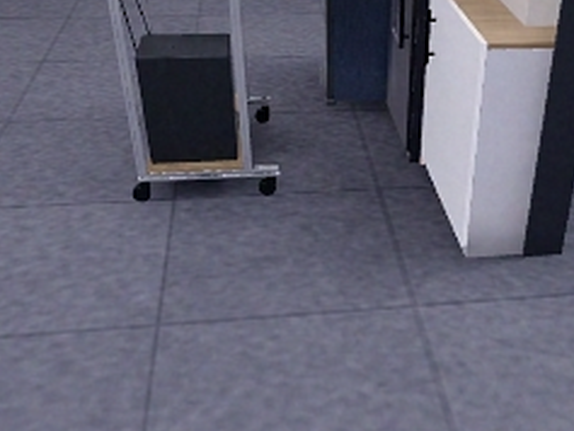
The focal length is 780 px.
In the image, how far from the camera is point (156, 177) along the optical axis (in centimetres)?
192.5

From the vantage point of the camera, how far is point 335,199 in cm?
193.3

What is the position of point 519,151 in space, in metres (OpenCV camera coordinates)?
(0.477, -0.133, 1.559)

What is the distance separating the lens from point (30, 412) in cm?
134.7

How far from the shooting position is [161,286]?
1.644 m

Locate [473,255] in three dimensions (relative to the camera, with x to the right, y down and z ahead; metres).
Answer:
(0.414, 0.088, 1.685)

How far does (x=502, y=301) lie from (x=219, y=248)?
0.636 metres

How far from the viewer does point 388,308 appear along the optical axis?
154.2 cm

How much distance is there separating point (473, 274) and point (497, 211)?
146 mm

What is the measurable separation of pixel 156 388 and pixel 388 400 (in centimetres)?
40.6

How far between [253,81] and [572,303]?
144.5 centimetres

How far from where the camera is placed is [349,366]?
139.8cm

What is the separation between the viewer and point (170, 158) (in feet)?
6.309

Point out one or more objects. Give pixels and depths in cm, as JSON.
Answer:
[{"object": "white cabinet door", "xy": [444, 23], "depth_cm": 173.0}, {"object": "fridge door", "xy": [405, 6], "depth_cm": 197.6}]

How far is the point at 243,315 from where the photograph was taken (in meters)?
1.545
